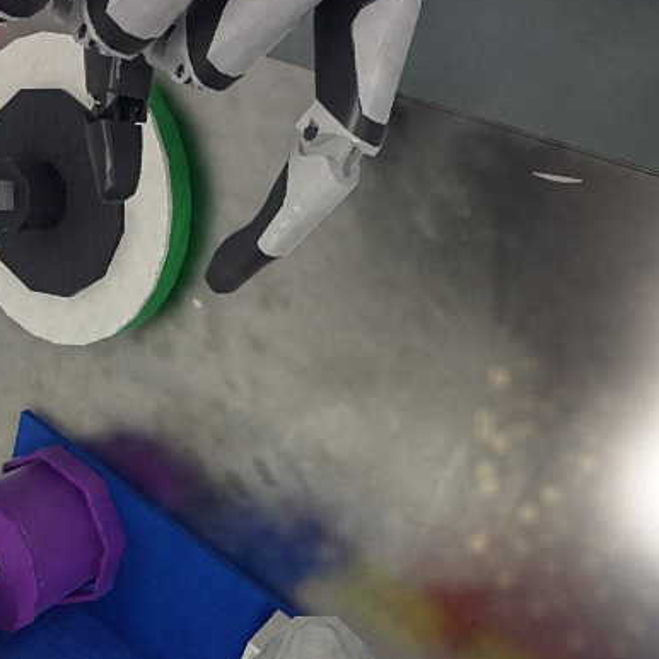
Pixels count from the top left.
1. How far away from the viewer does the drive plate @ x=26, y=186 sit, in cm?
That's 26.0 centimetres.
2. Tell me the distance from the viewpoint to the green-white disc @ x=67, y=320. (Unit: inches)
The depth is 11.7 inches.
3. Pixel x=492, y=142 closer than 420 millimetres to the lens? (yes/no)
Yes
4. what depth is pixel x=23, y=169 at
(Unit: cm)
Roughly 26.1 centimetres from the viewpoint.
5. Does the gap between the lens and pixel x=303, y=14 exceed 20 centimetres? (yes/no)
No
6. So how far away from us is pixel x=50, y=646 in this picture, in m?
About 0.320 metres from the camera.
